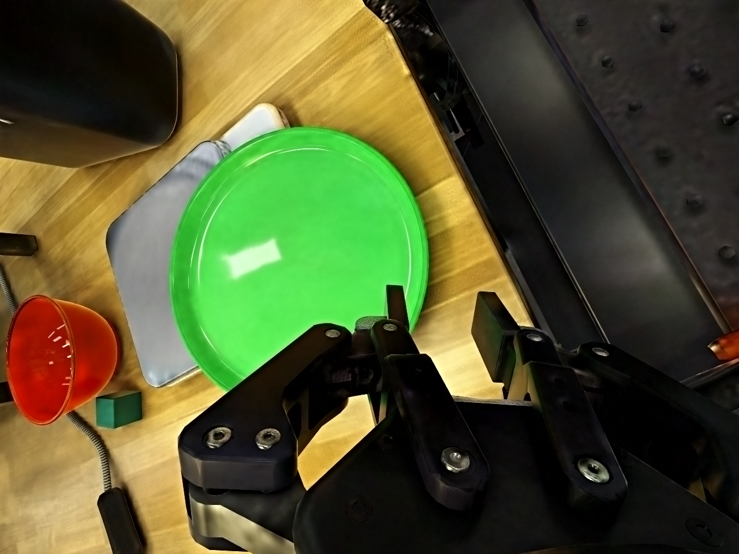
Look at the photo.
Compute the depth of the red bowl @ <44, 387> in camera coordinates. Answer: 36.5 cm
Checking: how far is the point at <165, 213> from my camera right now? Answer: 30.0 cm
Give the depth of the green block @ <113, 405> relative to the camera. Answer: 32.6 cm
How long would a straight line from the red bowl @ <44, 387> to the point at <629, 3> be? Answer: 52.2 cm
